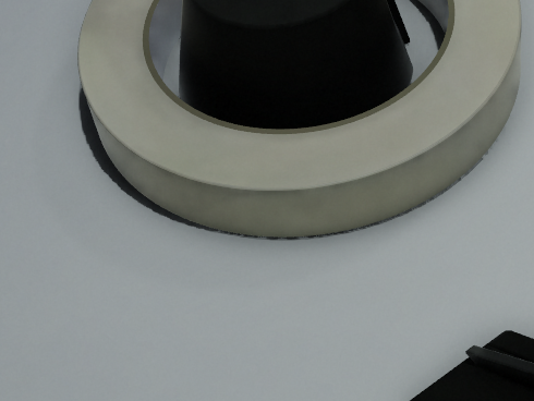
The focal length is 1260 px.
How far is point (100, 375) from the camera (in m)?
0.27
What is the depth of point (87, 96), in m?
0.31
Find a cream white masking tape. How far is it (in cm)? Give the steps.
Pixel: (195, 167)
Edges: (77, 60), (520, 60)
Apparent span = 520 - 77 = 443 px
Real span ≈ 11.1 cm
Depth = focal length * real span / apparent span = 1260 * 11.1 / 443 = 31.6 cm
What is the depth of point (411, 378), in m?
0.27
